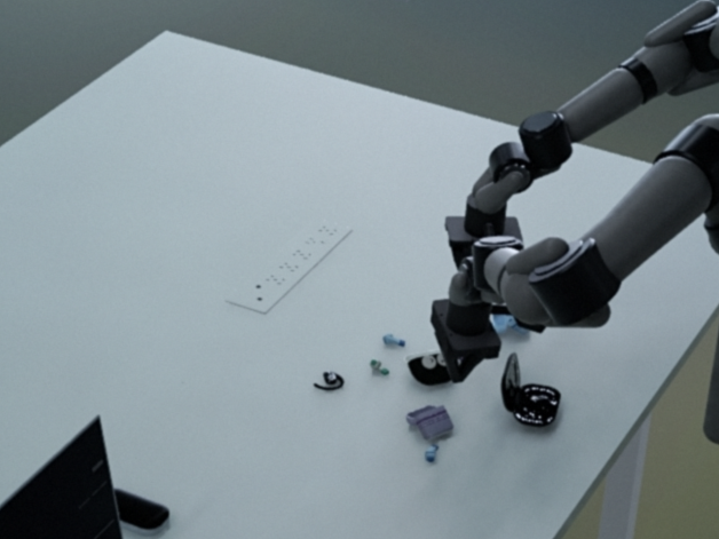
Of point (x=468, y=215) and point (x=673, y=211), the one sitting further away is point (x=468, y=215).
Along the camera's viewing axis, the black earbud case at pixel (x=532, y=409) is 3.00 meters out.
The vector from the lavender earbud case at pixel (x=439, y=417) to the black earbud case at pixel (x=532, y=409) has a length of 0.14 meters.
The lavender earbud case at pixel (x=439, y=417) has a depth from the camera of 2.95 meters.
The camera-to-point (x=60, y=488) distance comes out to 2.52 meters.
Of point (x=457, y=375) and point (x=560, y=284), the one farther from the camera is point (x=457, y=375).
